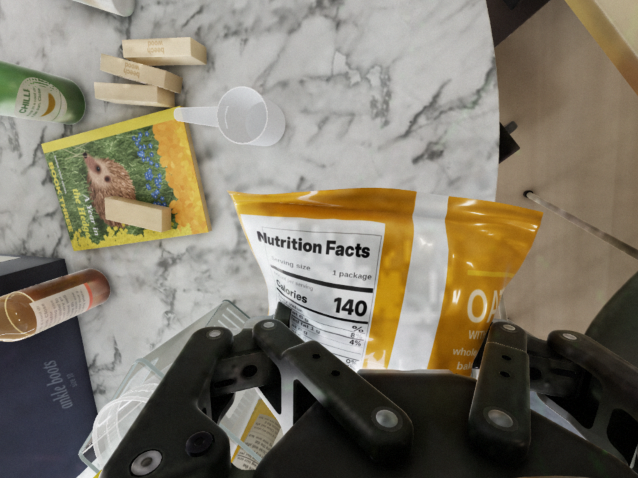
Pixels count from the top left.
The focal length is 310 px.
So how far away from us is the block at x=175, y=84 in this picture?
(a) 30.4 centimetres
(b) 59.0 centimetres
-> a
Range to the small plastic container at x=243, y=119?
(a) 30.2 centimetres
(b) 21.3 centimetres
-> a
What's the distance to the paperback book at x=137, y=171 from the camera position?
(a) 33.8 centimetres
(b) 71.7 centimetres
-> a
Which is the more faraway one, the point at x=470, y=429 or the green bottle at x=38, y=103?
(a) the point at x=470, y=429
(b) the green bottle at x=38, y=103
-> b
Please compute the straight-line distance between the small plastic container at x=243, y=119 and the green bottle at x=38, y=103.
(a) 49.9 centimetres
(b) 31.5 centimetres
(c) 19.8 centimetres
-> c
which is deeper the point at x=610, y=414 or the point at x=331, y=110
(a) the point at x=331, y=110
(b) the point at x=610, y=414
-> a
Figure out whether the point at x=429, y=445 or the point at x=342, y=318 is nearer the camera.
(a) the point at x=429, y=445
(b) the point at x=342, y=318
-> a
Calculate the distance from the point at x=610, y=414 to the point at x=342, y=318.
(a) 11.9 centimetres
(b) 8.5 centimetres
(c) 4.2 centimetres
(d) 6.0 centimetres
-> b
